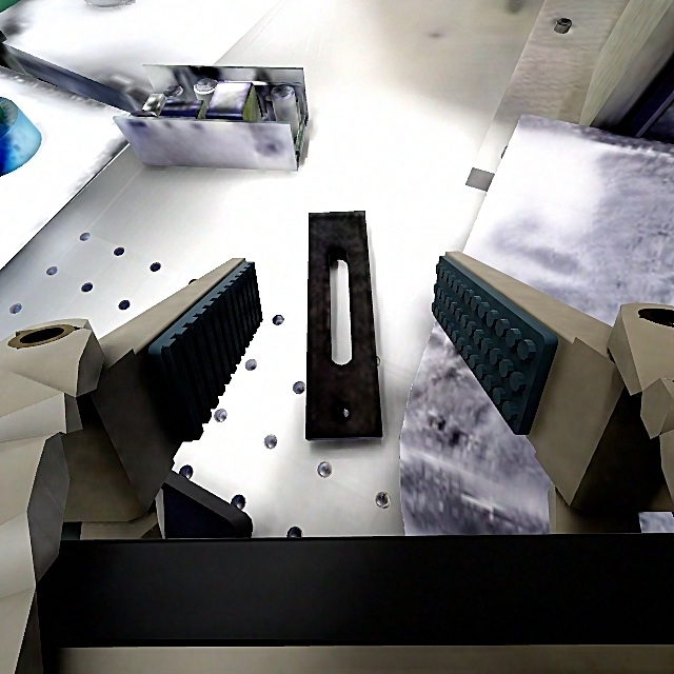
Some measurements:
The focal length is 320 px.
Give the 3D distance separating the dark slotted bar near x=339, y=239 and the spot at x=428, y=207. In millimetres, please. 59 mm
Give the 3D distance separating the spot at x=412, y=105 and the spot at x=57, y=28. In millimetres, please. 374 mm
Give the 3D distance separating the spot at x=320, y=119 and the spot at x=481, y=43. In millimetres, please. 147 mm
Give the 3D distance separating the spot at x=291, y=455 and the spot at x=479, y=418. In millimetres, please. 79 mm
